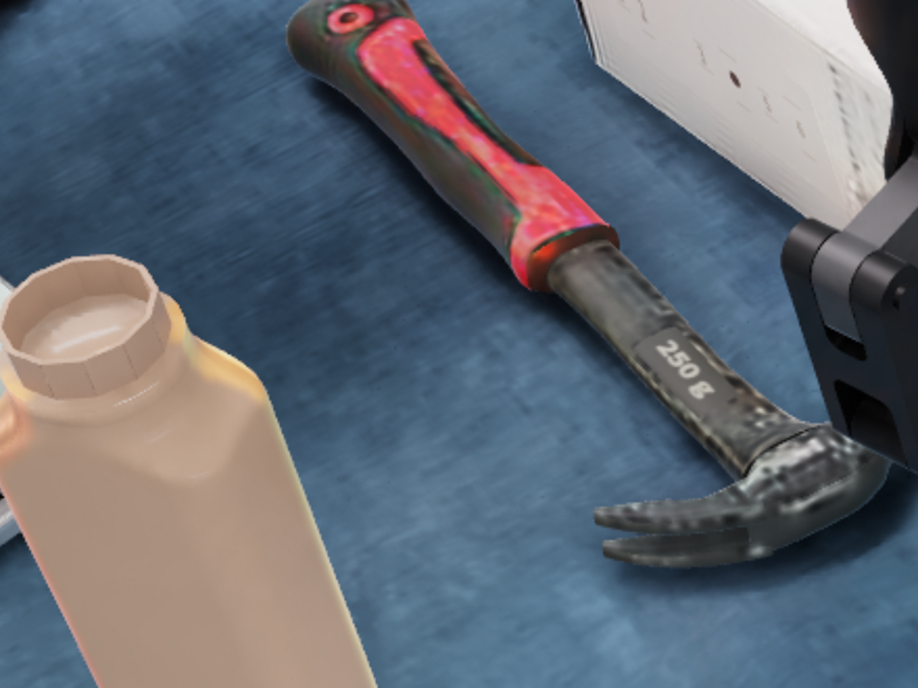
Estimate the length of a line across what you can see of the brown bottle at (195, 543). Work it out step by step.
Physical span ≈ 6.6 cm
Endpoints: (60, 610), (304, 491)
Apparent span = sqrt((304 - 60)^2 + (610 - 491)^2) = 271 px
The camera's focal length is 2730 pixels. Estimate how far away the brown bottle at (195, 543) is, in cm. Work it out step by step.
Distance = focal length * physical span / apparent span = 2730 * 6.6 / 271 = 66.5 cm
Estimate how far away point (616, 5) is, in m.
0.83
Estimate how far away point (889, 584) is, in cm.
72.2
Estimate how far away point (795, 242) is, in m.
0.50
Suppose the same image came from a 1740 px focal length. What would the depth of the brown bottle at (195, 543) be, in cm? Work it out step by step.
Distance = focal length * physical span / apparent span = 1740 * 6.6 / 271 = 42.4 cm
